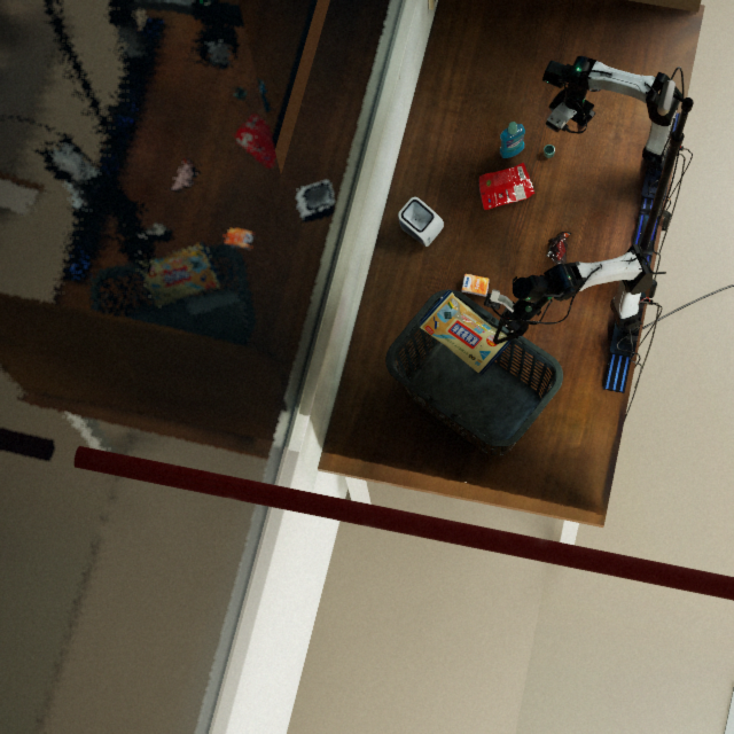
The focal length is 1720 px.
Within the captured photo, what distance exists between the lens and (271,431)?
166.81 inches

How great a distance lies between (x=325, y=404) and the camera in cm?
474.7

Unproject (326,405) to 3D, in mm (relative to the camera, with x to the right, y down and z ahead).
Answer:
(-113, 107, 4771)

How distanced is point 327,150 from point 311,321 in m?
0.496

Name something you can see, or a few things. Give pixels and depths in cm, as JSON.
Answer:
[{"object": "blue mouthwash bottle", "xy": [512, 139], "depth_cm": 501.5}, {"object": "red snack bag", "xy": [517, 180], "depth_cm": 507.4}, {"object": "grey plastic basket", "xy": [485, 421], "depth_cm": 483.4}]

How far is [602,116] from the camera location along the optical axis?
515.9 cm

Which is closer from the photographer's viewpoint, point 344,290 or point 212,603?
point 212,603

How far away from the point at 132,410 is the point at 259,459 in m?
1.260

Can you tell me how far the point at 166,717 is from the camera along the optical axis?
3709mm

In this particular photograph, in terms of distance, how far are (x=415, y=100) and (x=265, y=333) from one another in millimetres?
1539

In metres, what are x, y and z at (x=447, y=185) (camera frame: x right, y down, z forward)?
(0.241, -0.541, 5.114)

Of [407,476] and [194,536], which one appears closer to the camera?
[194,536]

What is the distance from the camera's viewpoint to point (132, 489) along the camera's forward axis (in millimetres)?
3026

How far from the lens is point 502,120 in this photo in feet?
16.973

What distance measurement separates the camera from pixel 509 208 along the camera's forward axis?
5077 mm

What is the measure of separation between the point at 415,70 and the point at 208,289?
206.9 centimetres

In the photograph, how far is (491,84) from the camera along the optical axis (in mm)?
5217

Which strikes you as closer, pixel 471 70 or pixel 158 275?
pixel 158 275
